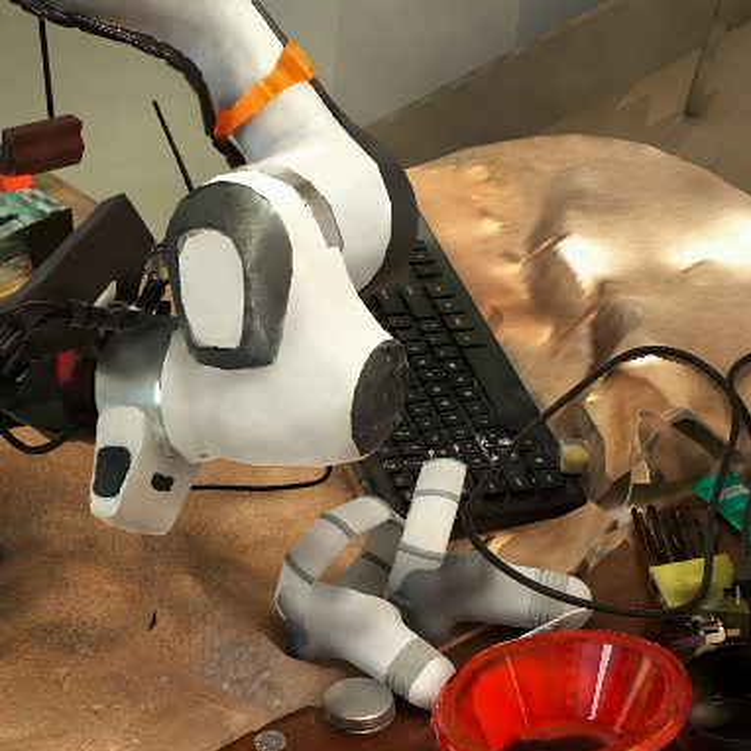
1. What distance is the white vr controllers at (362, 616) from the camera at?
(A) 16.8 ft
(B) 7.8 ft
B
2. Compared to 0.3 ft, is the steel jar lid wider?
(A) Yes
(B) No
B
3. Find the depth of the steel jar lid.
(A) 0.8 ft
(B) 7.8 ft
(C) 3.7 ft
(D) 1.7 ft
B
